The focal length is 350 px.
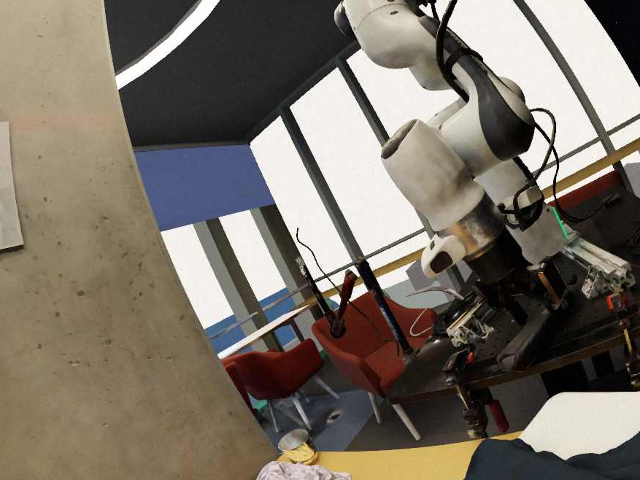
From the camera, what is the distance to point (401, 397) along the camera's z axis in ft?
1.858

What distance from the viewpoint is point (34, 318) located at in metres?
0.494

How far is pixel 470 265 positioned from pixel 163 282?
618mm

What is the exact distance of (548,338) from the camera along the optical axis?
1.371ft

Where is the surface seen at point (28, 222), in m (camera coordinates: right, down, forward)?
(-0.579, -0.018, 0.537)

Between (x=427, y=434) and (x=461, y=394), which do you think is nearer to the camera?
(x=461, y=394)

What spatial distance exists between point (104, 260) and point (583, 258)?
3.050 feet

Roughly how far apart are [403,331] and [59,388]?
6.288 feet

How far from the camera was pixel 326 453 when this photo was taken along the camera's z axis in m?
0.658

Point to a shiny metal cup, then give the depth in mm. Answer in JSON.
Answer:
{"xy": [302, 452], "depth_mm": 622}

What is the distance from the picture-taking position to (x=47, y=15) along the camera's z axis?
64.6 centimetres

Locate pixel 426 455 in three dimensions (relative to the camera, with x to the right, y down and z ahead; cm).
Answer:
(16.1, 36.0, 49.2)

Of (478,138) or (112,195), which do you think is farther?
(112,195)

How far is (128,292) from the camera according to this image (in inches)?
25.96

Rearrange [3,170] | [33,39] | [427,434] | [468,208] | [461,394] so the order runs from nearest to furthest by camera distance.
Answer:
[468,208] → [461,394] → [3,170] → [33,39] → [427,434]

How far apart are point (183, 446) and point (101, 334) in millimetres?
268

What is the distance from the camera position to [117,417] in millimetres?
536

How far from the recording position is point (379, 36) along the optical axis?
1.577 ft
